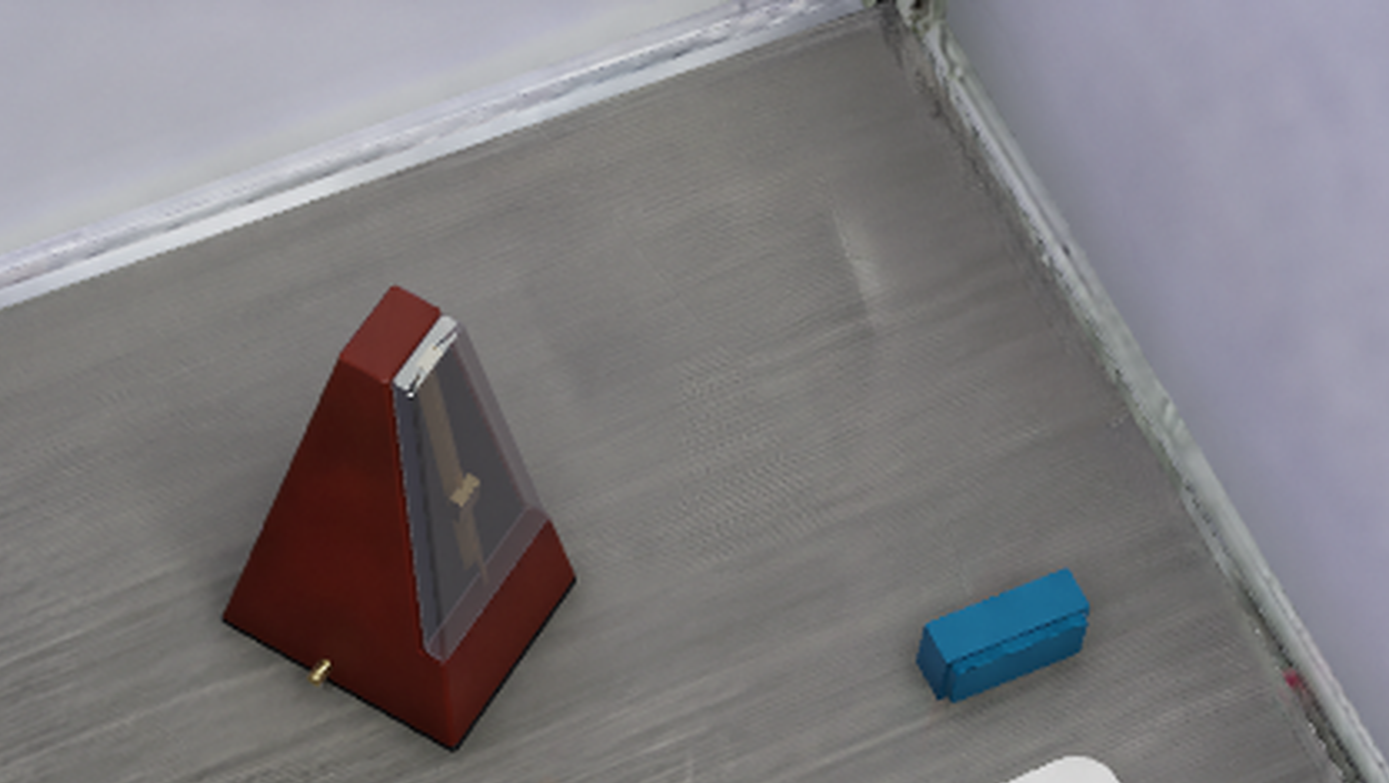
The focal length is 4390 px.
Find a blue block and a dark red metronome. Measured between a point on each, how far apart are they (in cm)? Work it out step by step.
Blue block: at (1010, 624), depth ≈ 171.8 cm
Dark red metronome: at (334, 618), depth ≈ 169.6 cm
Difference across the image ≈ 26.4 cm
Depth difference = 171.8 − 169.6 = 2.2 cm
Distance = √(difference across the image² + depth difference²) = √(26.4² + 2.2²) = 26.5 cm
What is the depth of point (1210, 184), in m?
1.755
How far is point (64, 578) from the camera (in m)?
1.753
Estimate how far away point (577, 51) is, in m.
1.916
